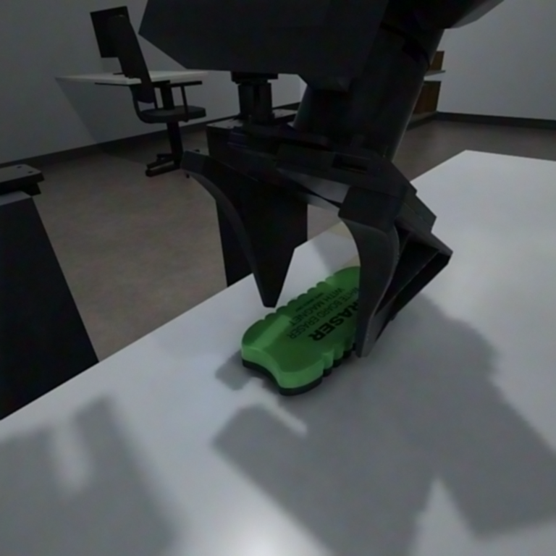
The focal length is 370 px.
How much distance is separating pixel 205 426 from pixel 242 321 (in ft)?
0.296

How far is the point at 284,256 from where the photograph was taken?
0.265m

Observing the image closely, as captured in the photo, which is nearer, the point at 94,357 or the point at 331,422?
the point at 331,422

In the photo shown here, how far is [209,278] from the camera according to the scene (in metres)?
1.740

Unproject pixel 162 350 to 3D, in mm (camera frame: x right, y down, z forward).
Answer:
(-79, 49, 255)

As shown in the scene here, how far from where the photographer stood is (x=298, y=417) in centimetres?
20.5

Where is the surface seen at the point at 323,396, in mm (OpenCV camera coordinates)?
(27, 68, 216)

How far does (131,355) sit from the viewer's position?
0.252 m

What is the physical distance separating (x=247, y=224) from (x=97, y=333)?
1405 millimetres

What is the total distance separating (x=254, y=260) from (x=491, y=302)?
186 mm

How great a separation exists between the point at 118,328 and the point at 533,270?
1.426 meters

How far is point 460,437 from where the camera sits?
0.626ft

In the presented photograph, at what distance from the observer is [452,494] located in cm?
16.7

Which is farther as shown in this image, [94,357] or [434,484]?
[94,357]

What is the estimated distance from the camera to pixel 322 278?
324 millimetres

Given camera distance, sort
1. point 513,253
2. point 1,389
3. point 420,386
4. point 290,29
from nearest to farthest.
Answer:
1. point 290,29
2. point 420,386
3. point 513,253
4. point 1,389

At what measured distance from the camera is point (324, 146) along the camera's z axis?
15.0 centimetres
